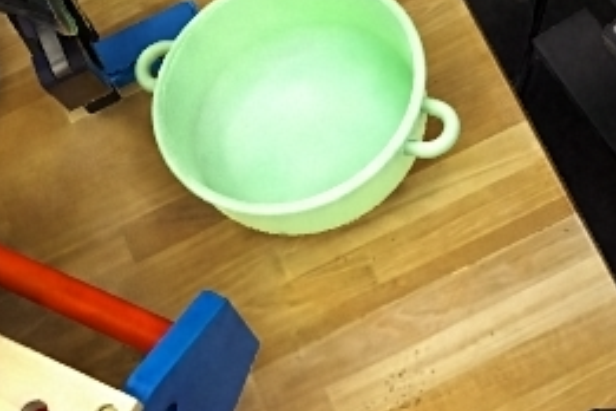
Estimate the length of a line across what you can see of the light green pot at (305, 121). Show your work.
True size: about 15.4 cm
Opposite edges: (167, 167), (419, 40)
Apparent size = sqrt((419 - 167)^2 + (167 - 40)^2) = 282 px
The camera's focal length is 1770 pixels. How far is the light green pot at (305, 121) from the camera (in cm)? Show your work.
Distance = focal length * true size / apparent size = 1770 * 15.4 / 282 = 96.7 cm
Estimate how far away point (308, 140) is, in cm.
102.1
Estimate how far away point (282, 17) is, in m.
1.04
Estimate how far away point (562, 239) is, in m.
0.96
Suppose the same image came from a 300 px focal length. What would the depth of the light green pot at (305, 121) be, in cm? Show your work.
Distance = focal length * true size / apparent size = 300 * 15.4 / 282 = 16.4 cm
